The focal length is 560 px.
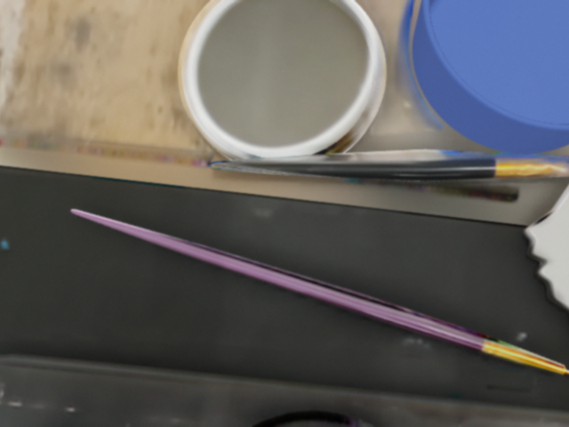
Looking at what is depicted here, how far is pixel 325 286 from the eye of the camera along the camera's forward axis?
0.533ft

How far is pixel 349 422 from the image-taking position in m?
0.144

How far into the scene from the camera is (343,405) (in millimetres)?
159

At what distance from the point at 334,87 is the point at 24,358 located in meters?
0.131

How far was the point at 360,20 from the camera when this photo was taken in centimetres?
19.8

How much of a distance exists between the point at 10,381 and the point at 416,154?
0.142 m

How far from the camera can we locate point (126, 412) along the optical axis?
162mm

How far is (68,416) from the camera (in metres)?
0.162

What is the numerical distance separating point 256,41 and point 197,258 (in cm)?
8.3

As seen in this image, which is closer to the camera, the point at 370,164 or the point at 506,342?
the point at 506,342

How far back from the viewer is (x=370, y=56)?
0.197m

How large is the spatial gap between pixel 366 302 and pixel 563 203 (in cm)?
6.6

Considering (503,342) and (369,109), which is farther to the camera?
(369,109)

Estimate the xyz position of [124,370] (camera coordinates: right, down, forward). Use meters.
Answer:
(-0.046, 0.045, 0.163)

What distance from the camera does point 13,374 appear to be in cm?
16.5

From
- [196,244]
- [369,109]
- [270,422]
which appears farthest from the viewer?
[369,109]

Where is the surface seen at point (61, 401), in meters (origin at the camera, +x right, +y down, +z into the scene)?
(-0.064, 0.054, 0.163)
